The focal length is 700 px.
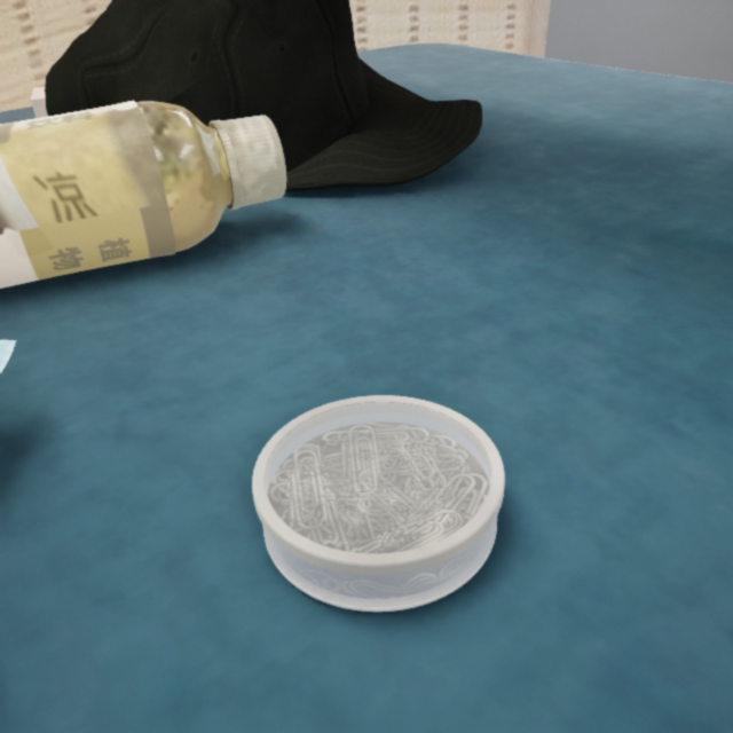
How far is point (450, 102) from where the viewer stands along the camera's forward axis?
1.375ft

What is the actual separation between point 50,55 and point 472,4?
0.495 metres

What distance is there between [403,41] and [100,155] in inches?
26.47

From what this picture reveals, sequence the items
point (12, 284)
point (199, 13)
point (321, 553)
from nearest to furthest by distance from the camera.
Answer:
point (321, 553) < point (12, 284) < point (199, 13)

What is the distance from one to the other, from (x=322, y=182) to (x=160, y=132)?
10.9 cm

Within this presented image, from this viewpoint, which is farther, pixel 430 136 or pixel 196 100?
pixel 430 136

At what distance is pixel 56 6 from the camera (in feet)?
2.274

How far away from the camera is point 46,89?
394 mm

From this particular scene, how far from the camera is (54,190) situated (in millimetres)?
269

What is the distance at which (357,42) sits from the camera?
827 millimetres

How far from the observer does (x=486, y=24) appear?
0.880 meters

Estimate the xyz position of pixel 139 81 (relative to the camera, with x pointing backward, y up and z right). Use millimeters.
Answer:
(-373, 152, -122)

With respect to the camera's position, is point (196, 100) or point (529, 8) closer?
point (196, 100)

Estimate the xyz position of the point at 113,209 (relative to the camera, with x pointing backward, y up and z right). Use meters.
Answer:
(-0.280, 0.063, -0.102)

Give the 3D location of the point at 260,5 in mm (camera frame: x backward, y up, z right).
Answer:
(-355, 184, -54)

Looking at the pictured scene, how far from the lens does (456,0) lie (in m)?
0.849

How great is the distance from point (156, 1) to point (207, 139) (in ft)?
0.458

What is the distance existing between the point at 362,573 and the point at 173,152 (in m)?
0.206

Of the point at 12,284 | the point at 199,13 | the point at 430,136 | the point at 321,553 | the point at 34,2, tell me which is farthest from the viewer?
the point at 34,2

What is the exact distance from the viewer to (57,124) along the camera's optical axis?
0.277 meters

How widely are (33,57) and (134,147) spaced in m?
0.542

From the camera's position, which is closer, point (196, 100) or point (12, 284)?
point (12, 284)

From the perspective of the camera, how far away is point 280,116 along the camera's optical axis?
1.257 feet
